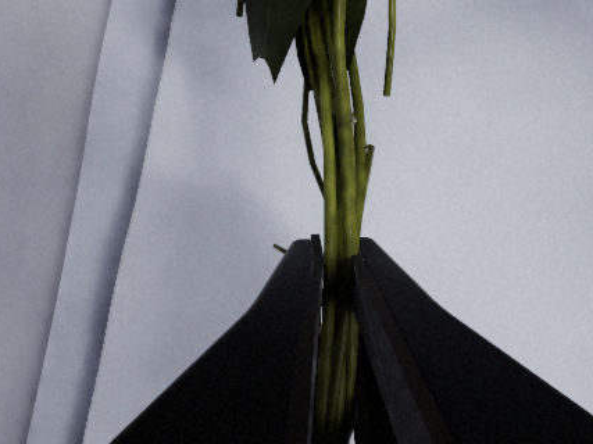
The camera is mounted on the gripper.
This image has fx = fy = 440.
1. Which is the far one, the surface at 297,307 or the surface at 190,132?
The surface at 190,132
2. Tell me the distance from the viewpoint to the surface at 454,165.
0.177 metres
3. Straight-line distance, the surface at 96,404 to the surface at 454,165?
0.170 metres
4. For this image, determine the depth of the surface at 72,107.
0.192 metres
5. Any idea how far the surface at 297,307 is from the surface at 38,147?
0.177 metres
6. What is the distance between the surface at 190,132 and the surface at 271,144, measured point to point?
0.034 metres
